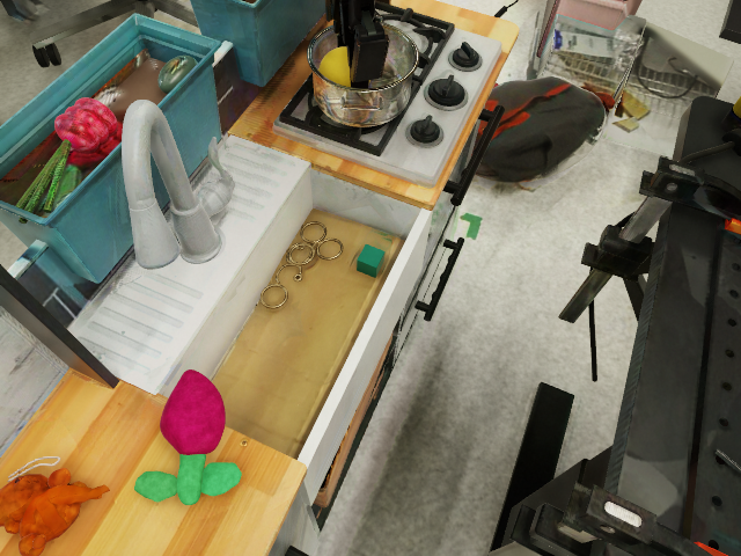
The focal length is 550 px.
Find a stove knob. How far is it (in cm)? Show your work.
Location: (442, 95)
Edge pixels: (430, 98), (462, 86)
Span in pixels = √((462 − 430)² + (98 − 86)²) = 34 px
True span ≈ 4.5 cm
Distance = focal length × true span ÷ span in pixels = 550 × 4.5 ÷ 34 = 72.8 cm
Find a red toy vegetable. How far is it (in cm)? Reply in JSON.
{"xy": [73, 129], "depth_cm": 46.7}
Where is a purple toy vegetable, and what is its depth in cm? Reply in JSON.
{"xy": [196, 431], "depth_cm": 45.7}
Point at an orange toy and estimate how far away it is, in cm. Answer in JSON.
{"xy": [54, 499], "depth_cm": 42.3}
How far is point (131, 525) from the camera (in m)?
0.453
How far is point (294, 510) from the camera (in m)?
0.534
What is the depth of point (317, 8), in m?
0.727
